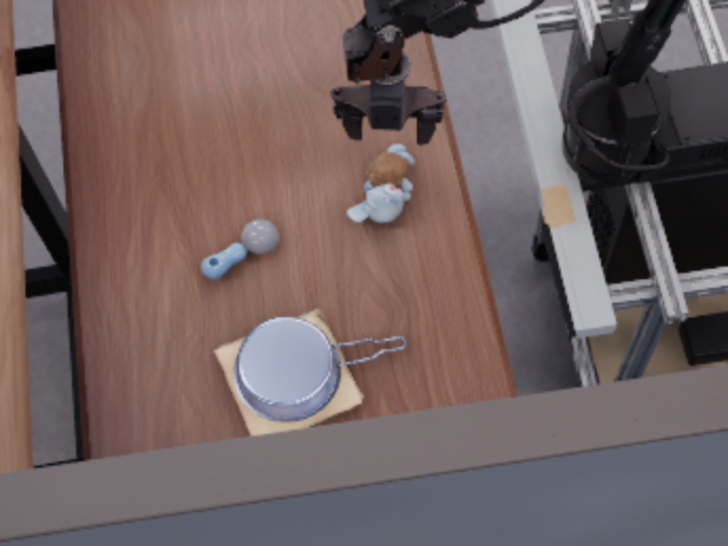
**So how far is the blue grey utensil at (x=263, y=240) from the silver metal pan at (x=299, y=373)? A rough figure will do. Answer in a sentence.**
In the real scene, the blue grey utensil at (x=263, y=240) and the silver metal pan at (x=299, y=373) are separated by 15 centimeters, point to point.

**So how far is the surface at (x=267, y=413) from the cloth at (x=348, y=384)? A rough figure will do. Answer in a sentence.**
In the real scene, the surface at (x=267, y=413) and the cloth at (x=348, y=384) are separated by 8 centimeters, point to point.

**So how far is the surface at (x=574, y=428) from the surface at (x=183, y=343)? A rough figure will do. Answer in a sentence.**
In the real scene, the surface at (x=574, y=428) and the surface at (x=183, y=343) are separated by 43 centimeters, point to point.

**So how far is the surface at (x=153, y=443) from the surface at (x=259, y=108)? A rough figure will do. Answer in a sentence.**
In the real scene, the surface at (x=153, y=443) and the surface at (x=259, y=108) are separated by 37 centimeters, point to point.

**So how far is the surface at (x=96, y=358) from the surface at (x=489, y=384)? A rough figure will do. Answer in a sentence.**
In the real scene, the surface at (x=96, y=358) and the surface at (x=489, y=384) are separated by 37 centimeters, point to point.

